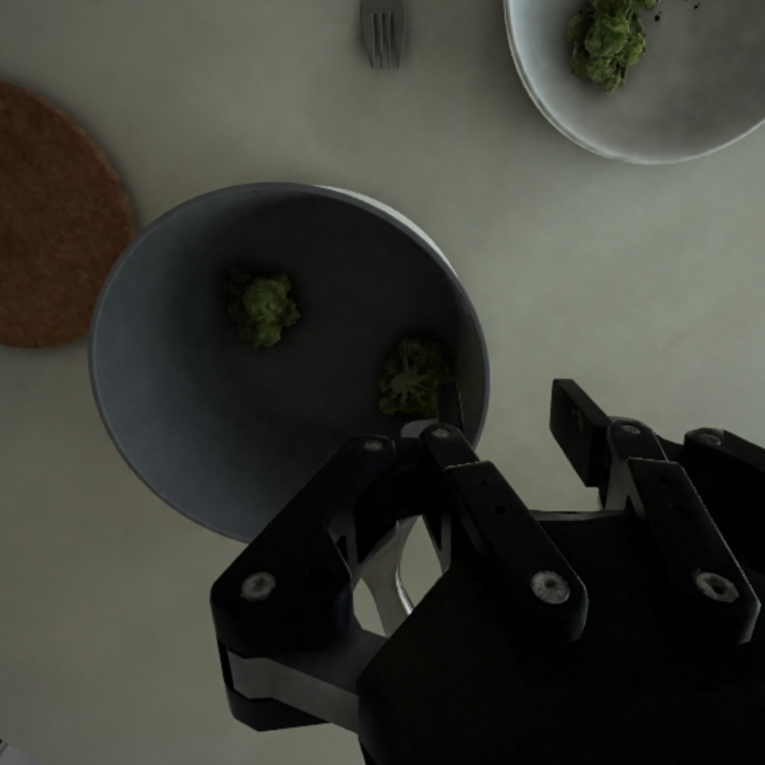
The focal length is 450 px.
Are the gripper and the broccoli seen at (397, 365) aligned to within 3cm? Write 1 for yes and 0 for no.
0
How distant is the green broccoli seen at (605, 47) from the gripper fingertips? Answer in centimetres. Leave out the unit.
21.3
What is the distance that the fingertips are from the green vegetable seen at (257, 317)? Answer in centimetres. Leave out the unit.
18.5
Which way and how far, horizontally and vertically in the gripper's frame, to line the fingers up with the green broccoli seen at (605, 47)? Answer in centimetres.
7.2 right and 15.3 up
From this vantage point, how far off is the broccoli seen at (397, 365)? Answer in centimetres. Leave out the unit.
32.1
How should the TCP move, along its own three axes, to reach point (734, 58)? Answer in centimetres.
15.9 right, 15.4 up and 15.2 forward
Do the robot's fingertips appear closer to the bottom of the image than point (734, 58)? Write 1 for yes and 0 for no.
1
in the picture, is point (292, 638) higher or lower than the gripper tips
lower
